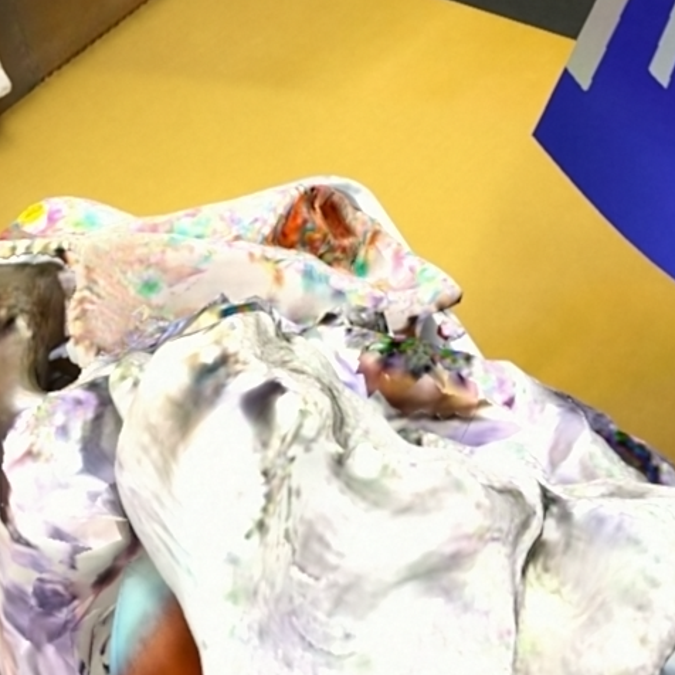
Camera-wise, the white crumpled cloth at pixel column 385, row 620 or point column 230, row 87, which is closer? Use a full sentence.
Between point column 230, row 87 and the white crumpled cloth at pixel column 385, row 620, the nearer to the camera turns out to be the white crumpled cloth at pixel column 385, row 620.
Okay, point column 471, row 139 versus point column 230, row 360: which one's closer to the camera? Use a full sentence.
Between point column 471, row 139 and point column 230, row 360, the one closer to the camera is point column 230, row 360.
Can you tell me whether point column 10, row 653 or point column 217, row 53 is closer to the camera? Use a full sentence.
Between point column 10, row 653 and point column 217, row 53, the one that comes first in depth is point column 10, row 653.
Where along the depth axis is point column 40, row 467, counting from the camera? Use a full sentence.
The image puts point column 40, row 467 at a depth of 0.347 metres.
